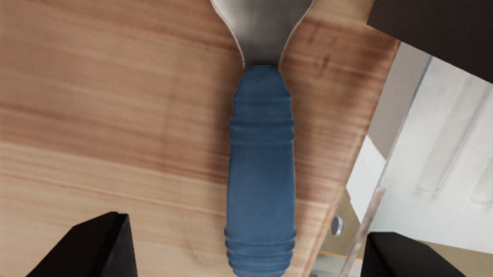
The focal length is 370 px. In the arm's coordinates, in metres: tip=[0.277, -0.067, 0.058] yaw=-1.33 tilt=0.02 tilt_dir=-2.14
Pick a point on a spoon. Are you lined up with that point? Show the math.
Spoon: at (266, 93)
Spot straight below the gripper: (246, 194)
Error right in the picture ≈ 0.005 m
Error up in the picture ≈ 0.030 m
Picture right, in the arm's axes = (cos(yaw), sin(yaw)) = (cos(-1.33), sin(-1.33)) = (0.238, -0.971)
Picture up, in the arm's axes = (-sin(yaw), cos(yaw)) = (0.971, 0.238)
Move = error right × picture right + error up × picture up = 0.005 × (0.238, -0.971) + 0.030 × (0.971, 0.238) = (0.030, 0.002) m
New position = tip + move = (0.277, -0.067) + (0.030, 0.002) = (0.307, -0.065) m
Distance to move = √(0.030² + 0.002²) = 0.030 m
Lined up (within 0.02 m)? 0.030 ≥ 0.02, so no
